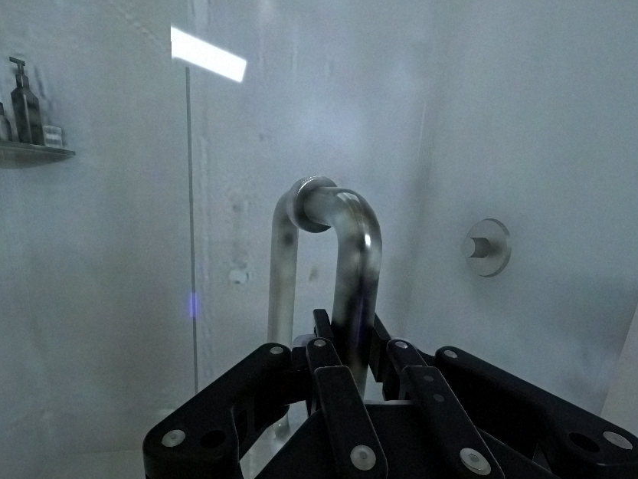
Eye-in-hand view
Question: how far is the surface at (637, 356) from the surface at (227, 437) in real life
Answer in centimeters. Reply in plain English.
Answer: Just about 74.2 centimetres.

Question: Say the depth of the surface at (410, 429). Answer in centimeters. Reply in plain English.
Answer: 7.9 centimetres from the camera.

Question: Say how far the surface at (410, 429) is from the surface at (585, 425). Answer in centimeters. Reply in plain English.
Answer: I'd say 5.0 centimetres.

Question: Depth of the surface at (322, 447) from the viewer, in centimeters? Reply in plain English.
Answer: Roughly 7.1 centimetres.

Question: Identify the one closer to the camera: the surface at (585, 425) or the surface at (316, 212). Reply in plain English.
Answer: The surface at (585, 425), it seems.

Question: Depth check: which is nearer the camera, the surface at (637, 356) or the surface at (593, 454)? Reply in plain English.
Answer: Closer: the surface at (593, 454)

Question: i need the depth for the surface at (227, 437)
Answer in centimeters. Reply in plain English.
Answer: I'd estimate 6.9 centimetres.

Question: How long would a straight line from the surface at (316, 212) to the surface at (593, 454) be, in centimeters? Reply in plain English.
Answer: Roughly 12.8 centimetres.

